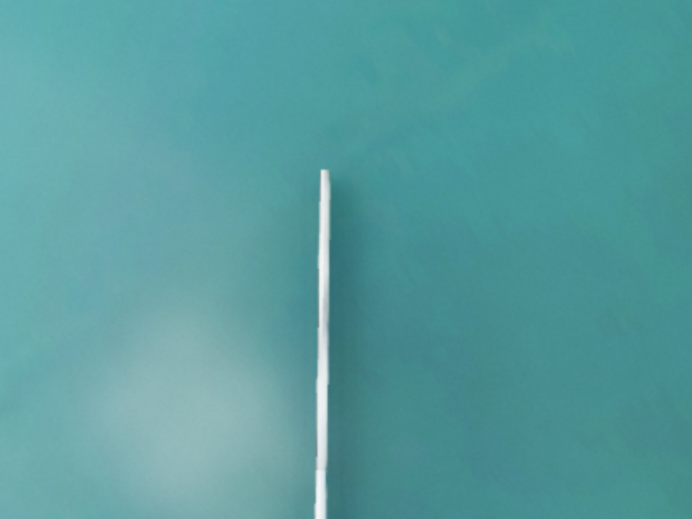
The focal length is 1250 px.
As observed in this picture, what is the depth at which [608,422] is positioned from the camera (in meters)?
0.108

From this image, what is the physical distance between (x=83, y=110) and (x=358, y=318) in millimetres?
32

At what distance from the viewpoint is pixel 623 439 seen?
0.108 metres

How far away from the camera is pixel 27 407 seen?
11.1cm

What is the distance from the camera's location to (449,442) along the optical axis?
4.28 inches

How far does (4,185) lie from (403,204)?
0.036 metres

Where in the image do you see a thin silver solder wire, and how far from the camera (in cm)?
[321, 319], 10.9 cm

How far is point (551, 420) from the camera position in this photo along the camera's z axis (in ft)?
0.357

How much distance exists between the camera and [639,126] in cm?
11.4

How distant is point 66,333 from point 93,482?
0.044ft

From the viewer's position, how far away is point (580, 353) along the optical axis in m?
0.110

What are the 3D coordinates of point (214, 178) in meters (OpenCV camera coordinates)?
(-0.012, -0.007, 0.115)

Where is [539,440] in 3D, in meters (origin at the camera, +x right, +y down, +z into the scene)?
(0.017, 0.016, 0.108)

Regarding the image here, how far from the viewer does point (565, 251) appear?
11.2 centimetres

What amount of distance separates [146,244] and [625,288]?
43 mm
